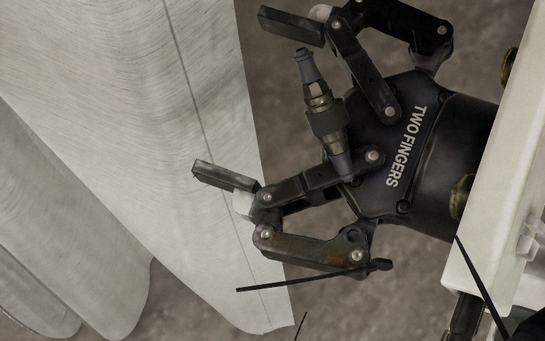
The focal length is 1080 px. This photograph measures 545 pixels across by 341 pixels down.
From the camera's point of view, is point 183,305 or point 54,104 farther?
point 183,305

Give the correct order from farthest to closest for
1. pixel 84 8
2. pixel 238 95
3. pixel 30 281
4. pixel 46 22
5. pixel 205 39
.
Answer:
pixel 30 281, pixel 238 95, pixel 205 39, pixel 46 22, pixel 84 8

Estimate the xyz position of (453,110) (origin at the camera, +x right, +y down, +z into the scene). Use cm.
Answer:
(8.8, -2.9, 53.0)

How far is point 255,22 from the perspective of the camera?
6.746 feet

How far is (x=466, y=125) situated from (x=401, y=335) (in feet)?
4.879

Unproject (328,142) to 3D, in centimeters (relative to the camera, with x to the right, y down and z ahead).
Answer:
(2.8, -1.4, 53.6)

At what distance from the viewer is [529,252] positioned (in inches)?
17.73

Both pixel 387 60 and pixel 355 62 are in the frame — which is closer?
pixel 355 62

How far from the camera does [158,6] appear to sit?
0.473 m

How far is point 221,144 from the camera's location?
70.9 cm

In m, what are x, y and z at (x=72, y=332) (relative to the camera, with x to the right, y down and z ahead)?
(-0.348, 0.282, 1.882)

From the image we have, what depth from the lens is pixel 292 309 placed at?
196.4cm

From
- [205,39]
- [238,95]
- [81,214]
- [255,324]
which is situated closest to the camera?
[205,39]

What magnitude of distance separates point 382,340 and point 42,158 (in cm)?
101.6

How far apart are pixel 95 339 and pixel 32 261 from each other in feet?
2.383

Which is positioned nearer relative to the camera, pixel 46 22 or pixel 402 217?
pixel 46 22

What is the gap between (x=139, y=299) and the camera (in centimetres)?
185.8

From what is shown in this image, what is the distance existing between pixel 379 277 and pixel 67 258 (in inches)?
32.14

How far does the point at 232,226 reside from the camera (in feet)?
3.140

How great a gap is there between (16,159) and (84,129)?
1.072 ft

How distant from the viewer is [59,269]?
1313 mm

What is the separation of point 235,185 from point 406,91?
10.0cm

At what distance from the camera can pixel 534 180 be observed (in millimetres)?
454
